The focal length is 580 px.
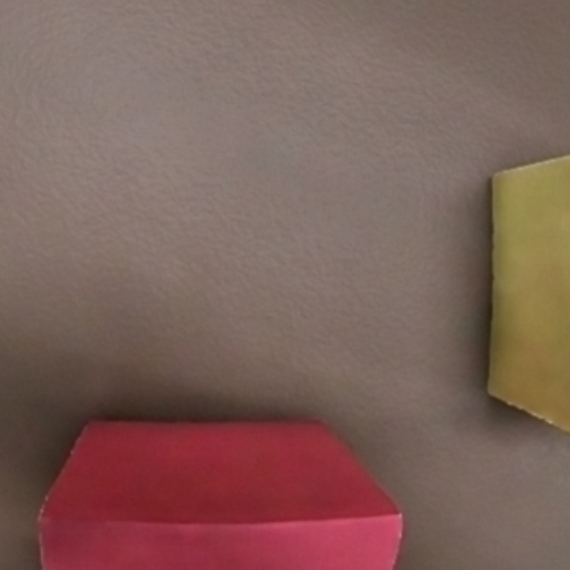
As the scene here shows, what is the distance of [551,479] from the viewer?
166 millimetres

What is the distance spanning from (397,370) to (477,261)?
0.037 m

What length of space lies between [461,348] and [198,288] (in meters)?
0.074

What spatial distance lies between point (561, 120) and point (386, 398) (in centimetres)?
9.8

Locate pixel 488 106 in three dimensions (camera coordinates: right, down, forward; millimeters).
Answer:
(60, -49, 154)

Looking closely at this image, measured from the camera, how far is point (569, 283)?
0.121m

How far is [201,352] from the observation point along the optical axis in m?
0.142

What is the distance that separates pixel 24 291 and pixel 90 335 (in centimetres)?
2.0

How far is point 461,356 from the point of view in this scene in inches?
6.14

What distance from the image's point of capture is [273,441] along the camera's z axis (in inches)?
5.06

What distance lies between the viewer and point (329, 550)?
0.290ft

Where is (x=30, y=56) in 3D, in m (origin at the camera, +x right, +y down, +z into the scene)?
(-0.064, -0.059, 0.129)

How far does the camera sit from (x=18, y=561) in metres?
0.136

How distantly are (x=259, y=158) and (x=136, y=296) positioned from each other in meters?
0.046

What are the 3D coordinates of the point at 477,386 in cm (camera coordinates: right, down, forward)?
(5.5, 2.9, 15.7)

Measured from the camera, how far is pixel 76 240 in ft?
0.441

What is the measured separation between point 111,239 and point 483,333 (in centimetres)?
10.4

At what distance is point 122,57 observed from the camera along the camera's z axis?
134 mm
